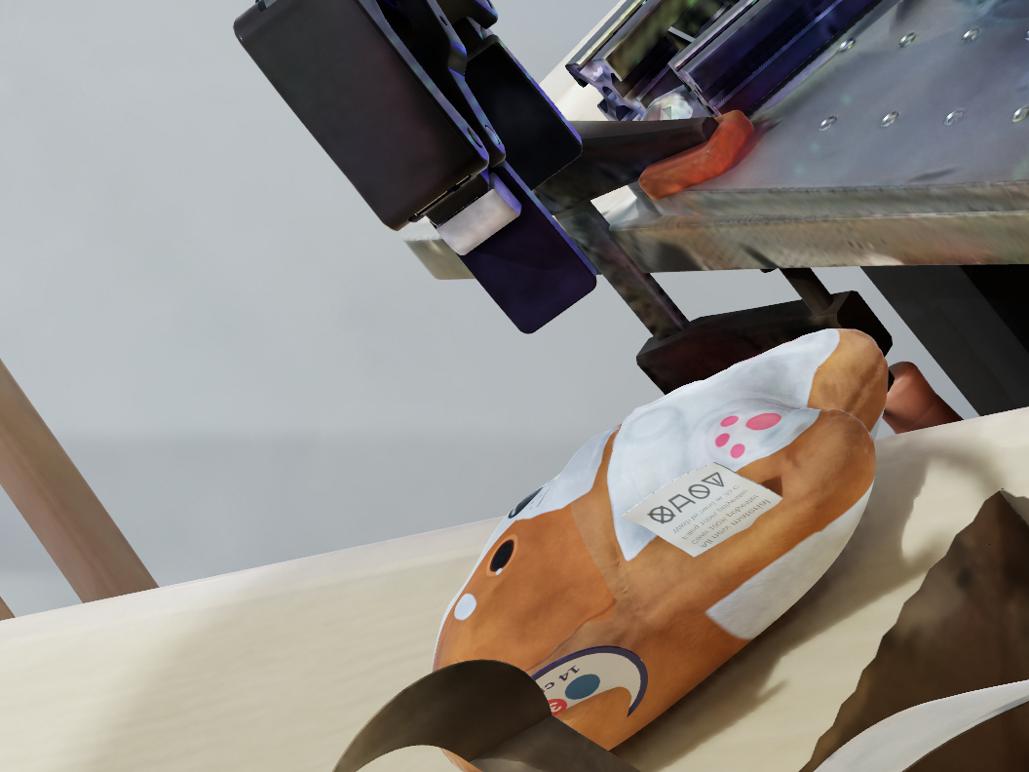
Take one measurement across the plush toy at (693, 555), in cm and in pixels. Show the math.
Real span ≈ 6.3 cm
Opposite edges: (594, 436), (759, 633)
Span in pixels = √((759 - 594)² + (633 - 436)²) = 257 px
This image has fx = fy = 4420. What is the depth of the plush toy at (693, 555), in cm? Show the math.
Distance = focal length · real span / span in pixels = 4420 · 6.3 / 257 = 108.4 cm
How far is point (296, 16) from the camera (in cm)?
96.7
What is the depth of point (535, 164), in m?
1.103
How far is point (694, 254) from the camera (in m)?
1.517
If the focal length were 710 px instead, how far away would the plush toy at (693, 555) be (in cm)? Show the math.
Distance = focal length · real span / span in pixels = 710 · 6.3 / 257 = 17.4 cm
